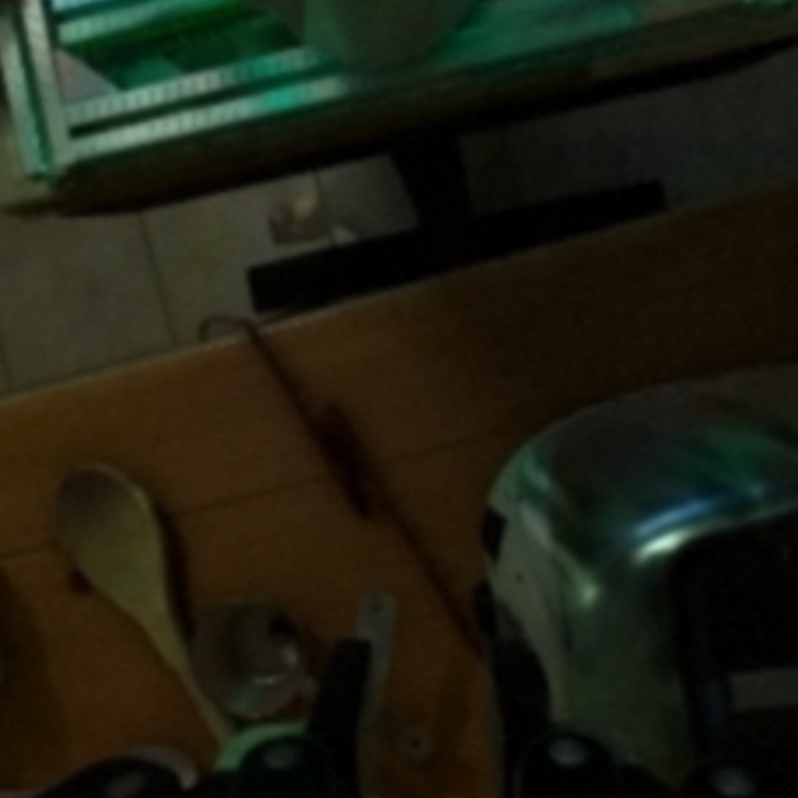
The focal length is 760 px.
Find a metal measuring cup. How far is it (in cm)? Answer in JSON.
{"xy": [215, 652], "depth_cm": 40.5}
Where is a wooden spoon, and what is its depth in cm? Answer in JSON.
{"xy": [110, 551], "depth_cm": 41.0}
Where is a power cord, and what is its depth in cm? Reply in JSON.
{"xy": [337, 425], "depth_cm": 39.3}
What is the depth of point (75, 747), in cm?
42.9
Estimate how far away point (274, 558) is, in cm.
40.8
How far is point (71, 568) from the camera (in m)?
0.420
